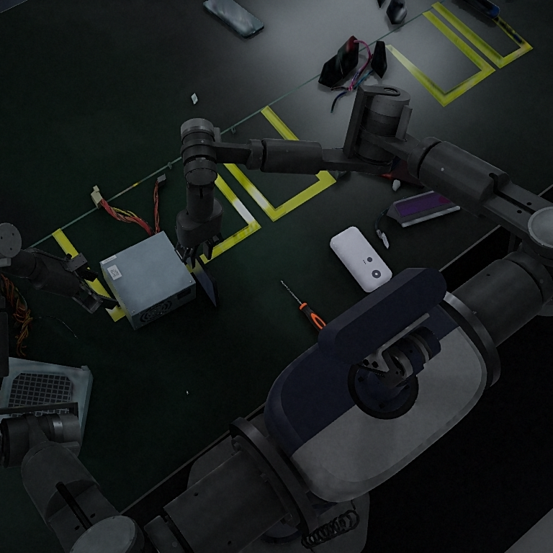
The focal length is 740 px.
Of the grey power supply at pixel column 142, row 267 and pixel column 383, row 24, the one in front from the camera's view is the grey power supply at pixel column 142, row 267.
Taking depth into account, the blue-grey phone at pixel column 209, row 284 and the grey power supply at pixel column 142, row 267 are 0.14 m apart.
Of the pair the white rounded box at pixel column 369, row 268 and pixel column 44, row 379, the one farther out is the white rounded box at pixel column 369, row 268.
